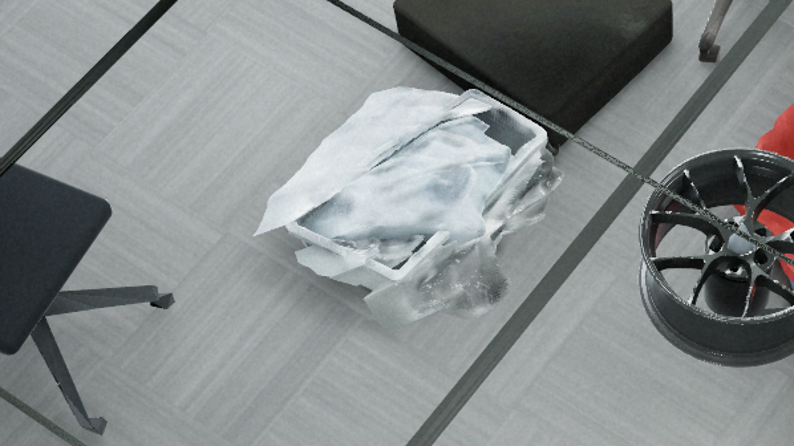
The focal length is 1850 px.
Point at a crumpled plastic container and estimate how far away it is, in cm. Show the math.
Pixel: (454, 173)
Endpoints: (331, 134), (495, 250)
Apparent size = sqrt((495 - 331)**2 + (250 - 134)**2) = 201 px
Physical size ~ 58.1 cm
Distance from the camera = focal length * physical size / apparent size = 1850 * 58.1 / 201 = 534.8 cm
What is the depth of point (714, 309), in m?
4.173
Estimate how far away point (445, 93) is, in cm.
518.5
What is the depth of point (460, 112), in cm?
513.0
